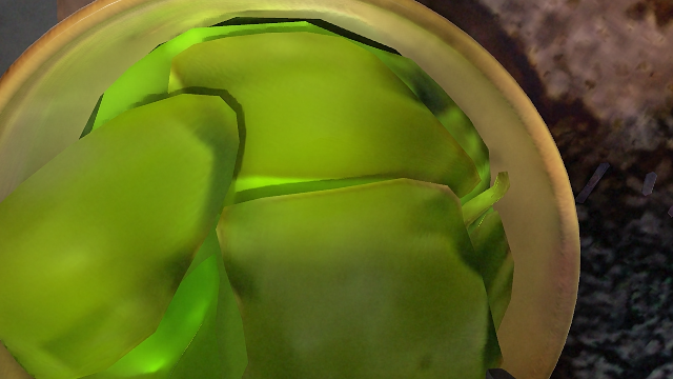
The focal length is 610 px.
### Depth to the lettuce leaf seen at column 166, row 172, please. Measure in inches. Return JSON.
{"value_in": 4.2}

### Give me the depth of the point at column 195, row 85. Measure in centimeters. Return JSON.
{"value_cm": 10.9}

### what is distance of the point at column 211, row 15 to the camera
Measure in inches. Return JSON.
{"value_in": 5.0}

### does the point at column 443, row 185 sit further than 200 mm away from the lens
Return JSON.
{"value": false}

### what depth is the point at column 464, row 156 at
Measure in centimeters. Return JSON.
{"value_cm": 11.3}

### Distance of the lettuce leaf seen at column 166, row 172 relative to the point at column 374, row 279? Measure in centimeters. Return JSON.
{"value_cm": 4.2}

